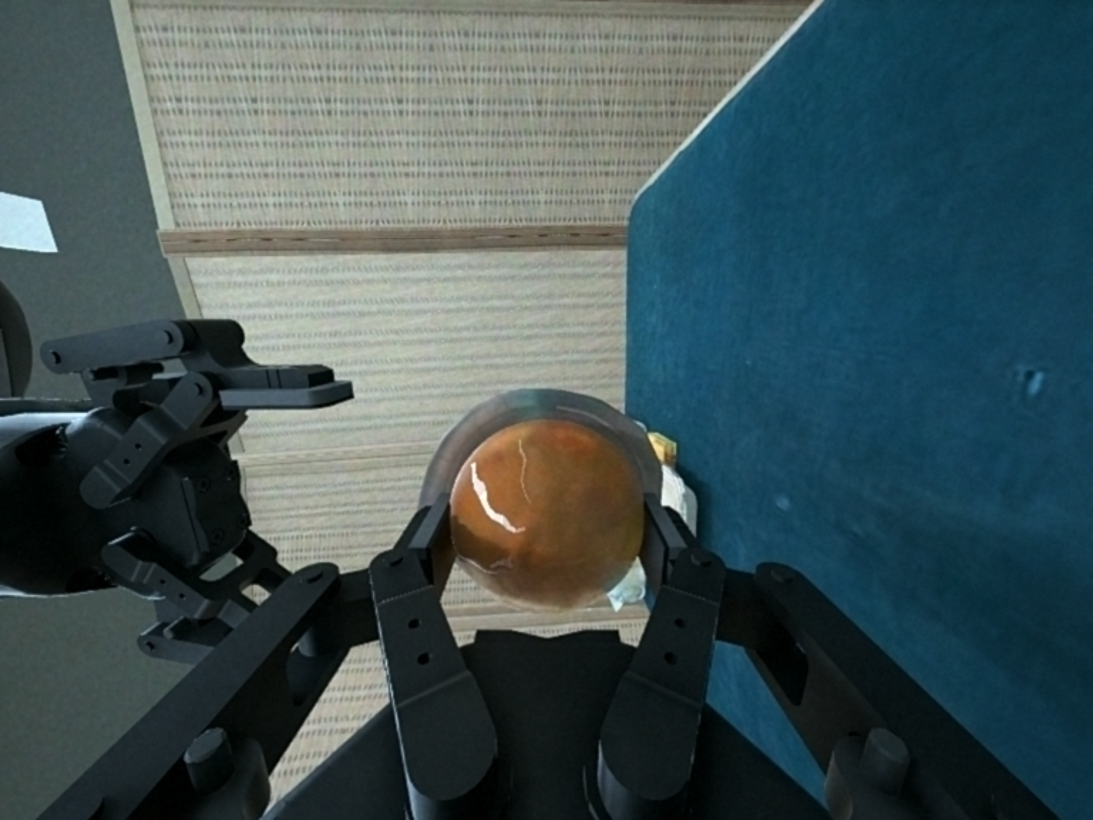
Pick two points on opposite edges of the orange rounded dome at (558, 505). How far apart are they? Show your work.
Physical size ≈ 8.0 cm
Opposite edges: (438, 445), (640, 546)
Size in pixels = √((640 - 438)² + (546 - 445)²) = 226 px
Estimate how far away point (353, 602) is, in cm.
9.6
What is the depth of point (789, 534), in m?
0.30
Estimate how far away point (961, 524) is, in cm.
18.1
